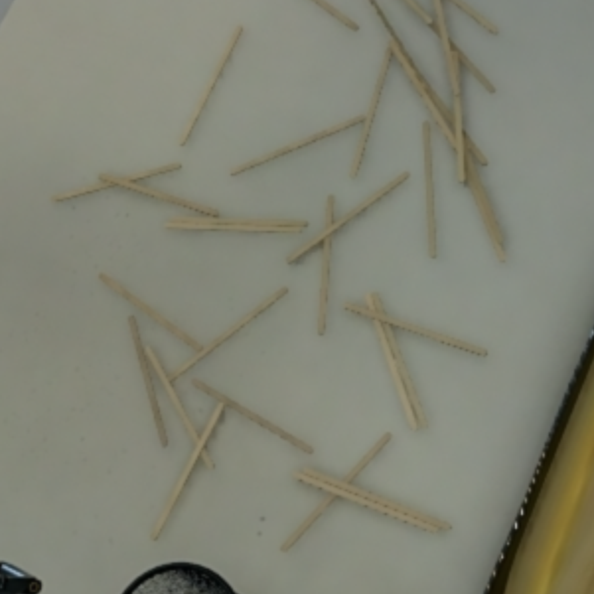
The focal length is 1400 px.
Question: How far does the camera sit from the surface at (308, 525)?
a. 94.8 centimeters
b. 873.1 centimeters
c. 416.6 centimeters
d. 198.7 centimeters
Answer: a

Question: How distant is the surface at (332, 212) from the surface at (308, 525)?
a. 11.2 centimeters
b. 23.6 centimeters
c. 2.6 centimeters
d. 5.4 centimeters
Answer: b

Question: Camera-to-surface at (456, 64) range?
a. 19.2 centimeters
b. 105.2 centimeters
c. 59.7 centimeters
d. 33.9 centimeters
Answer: b

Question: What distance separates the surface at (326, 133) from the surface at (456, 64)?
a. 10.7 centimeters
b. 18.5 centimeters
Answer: a

